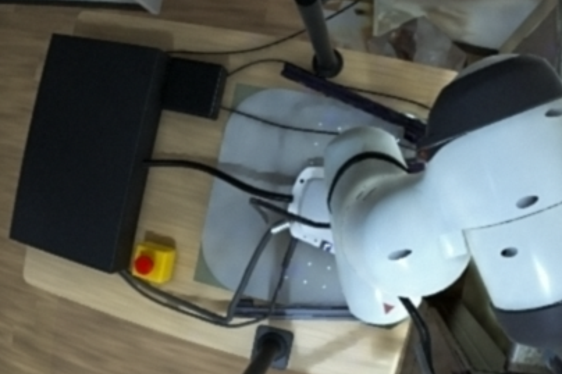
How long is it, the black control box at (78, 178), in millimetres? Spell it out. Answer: Four hundred seventy-five millimetres
